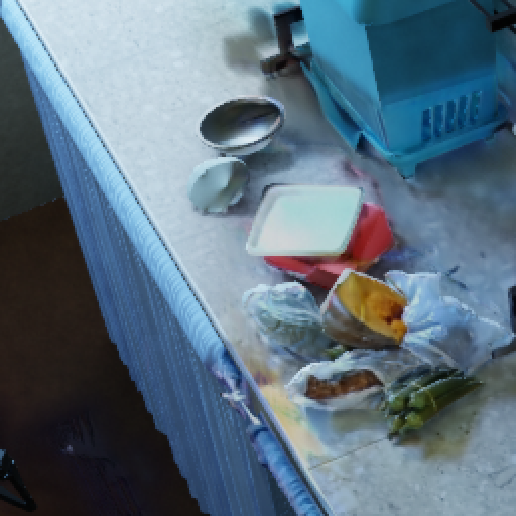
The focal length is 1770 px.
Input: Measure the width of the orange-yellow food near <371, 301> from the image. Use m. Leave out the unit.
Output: 0.12
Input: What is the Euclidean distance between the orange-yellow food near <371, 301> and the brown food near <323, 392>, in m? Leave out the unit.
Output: 0.16
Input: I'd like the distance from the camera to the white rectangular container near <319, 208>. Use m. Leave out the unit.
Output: 2.76
